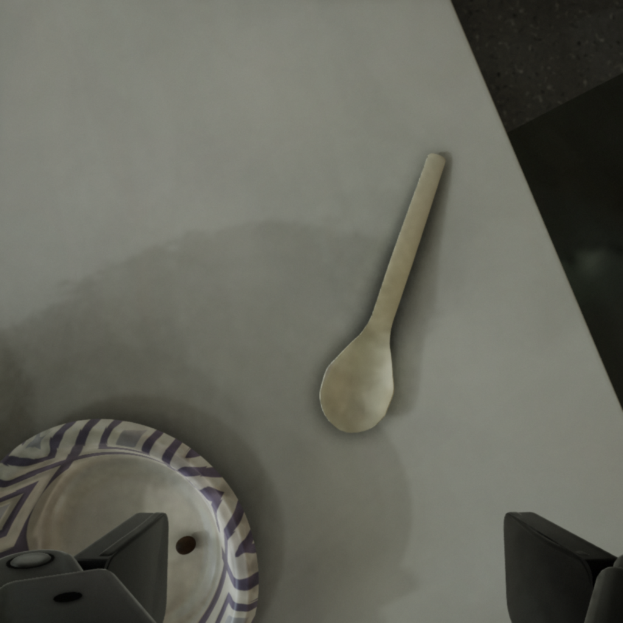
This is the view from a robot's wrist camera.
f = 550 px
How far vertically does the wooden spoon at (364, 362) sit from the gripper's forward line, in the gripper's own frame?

Up: 5.1 centimeters

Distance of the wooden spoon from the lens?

About 28.4 centimeters

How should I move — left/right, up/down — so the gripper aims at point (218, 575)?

Left: 5.4 centimeters, then down: 5.8 centimeters

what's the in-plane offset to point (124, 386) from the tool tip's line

Left: 10.7 centimeters, then up: 4.0 centimeters

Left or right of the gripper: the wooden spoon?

Right

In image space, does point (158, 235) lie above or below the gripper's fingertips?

Above

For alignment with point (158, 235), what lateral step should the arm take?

Left: 8.8 centimeters

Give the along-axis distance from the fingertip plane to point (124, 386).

About 17.3 centimeters

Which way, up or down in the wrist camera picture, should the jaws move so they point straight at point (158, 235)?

Up

